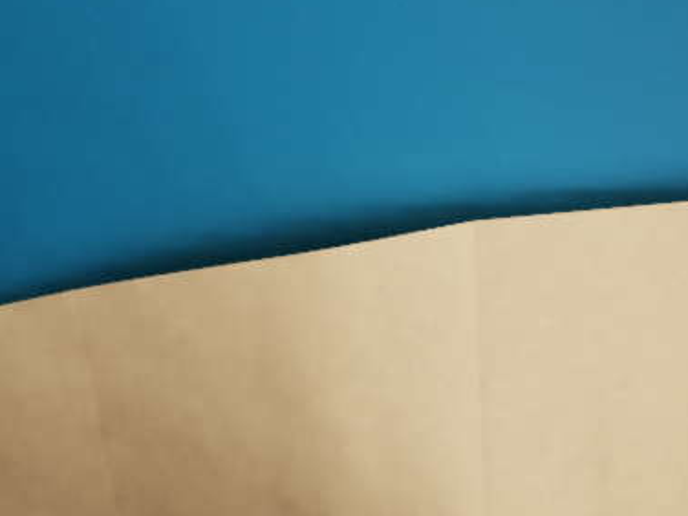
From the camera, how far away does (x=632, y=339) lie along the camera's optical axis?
97 mm

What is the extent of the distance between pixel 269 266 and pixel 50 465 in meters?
0.03

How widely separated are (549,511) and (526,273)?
2.5 cm

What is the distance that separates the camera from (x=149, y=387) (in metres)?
0.10

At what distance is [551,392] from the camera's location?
99 millimetres

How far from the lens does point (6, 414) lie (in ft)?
0.32

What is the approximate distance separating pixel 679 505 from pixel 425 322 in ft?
0.11

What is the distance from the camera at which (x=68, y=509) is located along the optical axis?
10.1 centimetres

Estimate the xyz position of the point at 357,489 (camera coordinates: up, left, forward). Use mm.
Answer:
(-21, -1, 100)

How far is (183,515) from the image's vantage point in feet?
0.33

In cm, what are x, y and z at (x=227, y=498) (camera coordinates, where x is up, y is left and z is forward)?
(-2.1, 1.0, 10.0)

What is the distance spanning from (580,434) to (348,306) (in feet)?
0.08

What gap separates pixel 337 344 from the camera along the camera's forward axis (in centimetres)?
9.3

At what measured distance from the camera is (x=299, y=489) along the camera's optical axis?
100 mm

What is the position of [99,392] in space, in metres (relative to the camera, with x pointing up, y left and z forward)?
(-0.012, 0.021, 0.096)

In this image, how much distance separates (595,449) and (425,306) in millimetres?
22

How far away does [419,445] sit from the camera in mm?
99
